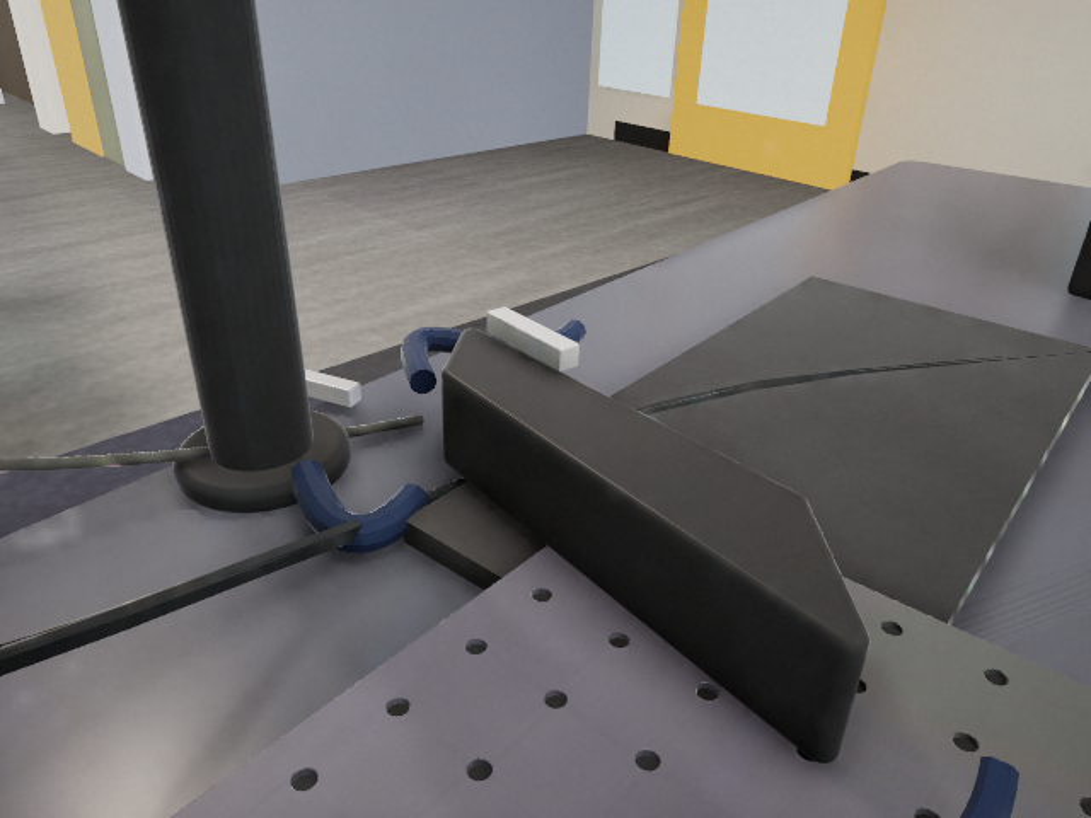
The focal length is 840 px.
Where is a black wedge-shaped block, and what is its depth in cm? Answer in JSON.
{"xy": [761, 633], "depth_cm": 18.1}
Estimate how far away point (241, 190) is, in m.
0.237
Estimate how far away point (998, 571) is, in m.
0.259
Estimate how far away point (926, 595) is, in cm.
23.5
